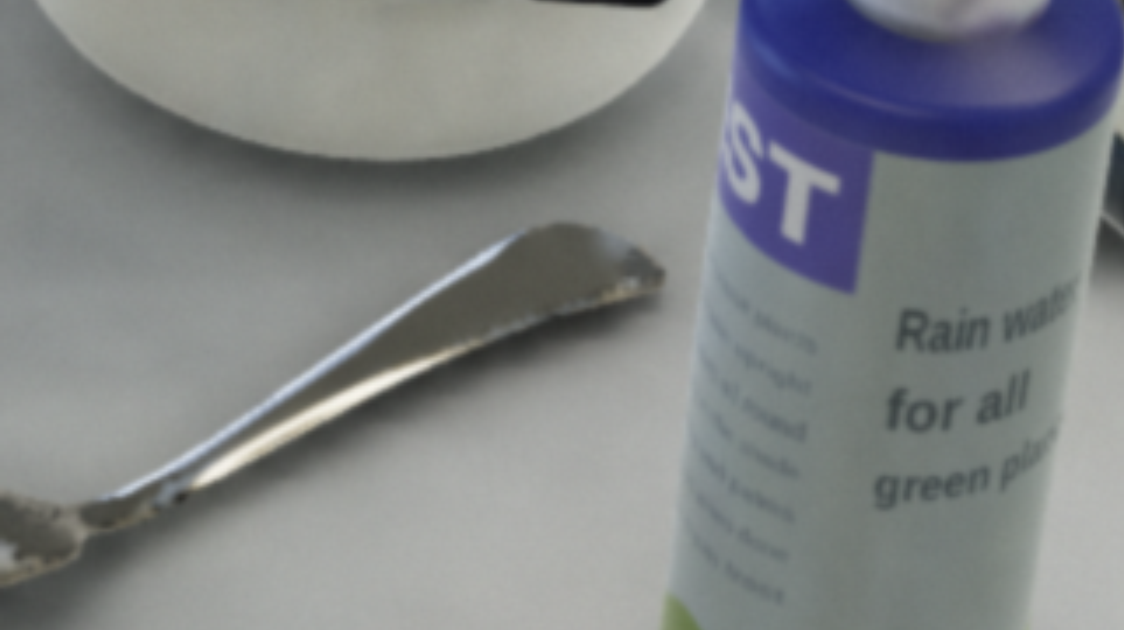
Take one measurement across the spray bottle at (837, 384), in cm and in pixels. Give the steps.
Real size ≈ 5.0 cm
Endpoints: (690, 364), (1064, 417)
Apparent size = √((1064 − 690)² + (417 − 364)²) = 378 px
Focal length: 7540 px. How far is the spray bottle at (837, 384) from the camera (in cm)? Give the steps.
Depth = focal length × real size ÷ apparent size = 7540 × 5.0 ÷ 378 = 99.7 cm
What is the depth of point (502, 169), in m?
1.180
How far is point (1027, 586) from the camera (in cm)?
102.3
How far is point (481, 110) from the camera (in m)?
1.160
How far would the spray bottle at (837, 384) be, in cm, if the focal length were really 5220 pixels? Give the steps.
Depth = focal length × real size ÷ apparent size = 5220 × 5.0 ÷ 378 = 69.0 cm
